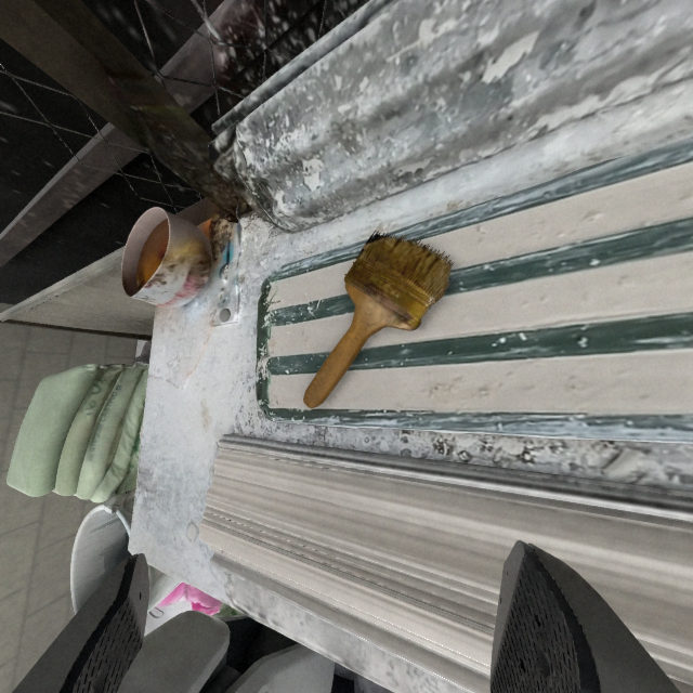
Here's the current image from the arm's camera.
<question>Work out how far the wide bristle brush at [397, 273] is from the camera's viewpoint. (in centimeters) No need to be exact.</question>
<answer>21 cm.</answer>
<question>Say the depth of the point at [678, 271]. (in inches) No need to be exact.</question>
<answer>6 in.</answer>
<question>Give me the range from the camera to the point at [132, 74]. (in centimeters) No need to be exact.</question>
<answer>24 cm.</answer>
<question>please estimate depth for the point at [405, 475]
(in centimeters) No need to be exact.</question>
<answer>21 cm.</answer>
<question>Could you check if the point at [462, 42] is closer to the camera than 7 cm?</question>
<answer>No.</answer>
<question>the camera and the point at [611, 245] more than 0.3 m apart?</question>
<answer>No.</answer>
